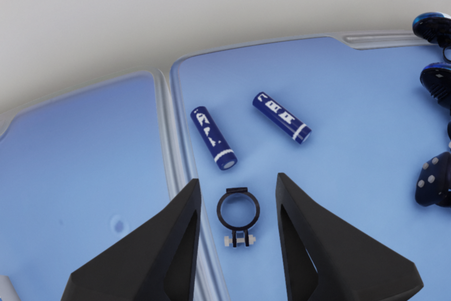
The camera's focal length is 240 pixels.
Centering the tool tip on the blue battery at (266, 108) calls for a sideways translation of 2 cm right.
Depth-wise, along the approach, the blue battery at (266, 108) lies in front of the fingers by 8 cm.
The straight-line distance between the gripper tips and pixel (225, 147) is 5 cm.
